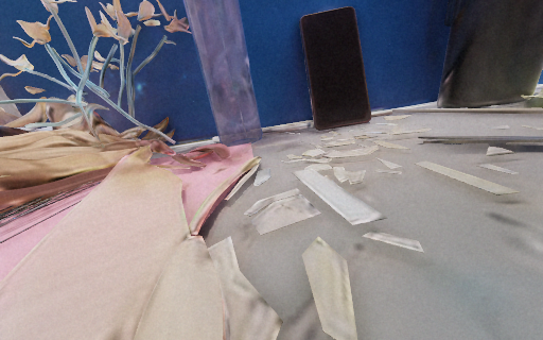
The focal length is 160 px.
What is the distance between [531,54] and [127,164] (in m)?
0.42

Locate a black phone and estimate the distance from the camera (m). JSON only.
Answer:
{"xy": [325, 74], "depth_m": 0.234}

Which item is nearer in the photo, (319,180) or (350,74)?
(319,180)

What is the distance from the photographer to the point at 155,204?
3.05 inches

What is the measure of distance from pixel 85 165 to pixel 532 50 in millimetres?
466

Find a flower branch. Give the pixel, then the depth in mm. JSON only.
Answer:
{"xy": [147, 13], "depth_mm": 203}

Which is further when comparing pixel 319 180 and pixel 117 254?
pixel 319 180

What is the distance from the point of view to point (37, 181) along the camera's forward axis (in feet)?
0.41

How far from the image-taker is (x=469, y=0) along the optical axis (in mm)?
196

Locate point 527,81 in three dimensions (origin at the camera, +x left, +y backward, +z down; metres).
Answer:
(-0.294, -0.189, -0.102)

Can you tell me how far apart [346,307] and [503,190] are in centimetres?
7.6

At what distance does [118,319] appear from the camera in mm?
33

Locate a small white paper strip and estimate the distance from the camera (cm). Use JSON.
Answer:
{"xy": [329, 190], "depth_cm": 7.1}

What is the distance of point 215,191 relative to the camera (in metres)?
0.09

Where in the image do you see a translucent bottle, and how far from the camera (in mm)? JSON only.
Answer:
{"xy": [217, 27], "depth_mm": 175}

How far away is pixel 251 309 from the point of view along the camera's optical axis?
3.7cm

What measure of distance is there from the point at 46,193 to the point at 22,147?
5.7 centimetres

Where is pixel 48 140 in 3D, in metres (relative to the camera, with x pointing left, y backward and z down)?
(0.213, -0.157, -0.028)

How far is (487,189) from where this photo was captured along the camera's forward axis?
0.203 feet

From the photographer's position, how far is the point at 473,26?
196mm

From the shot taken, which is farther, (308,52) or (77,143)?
(308,52)
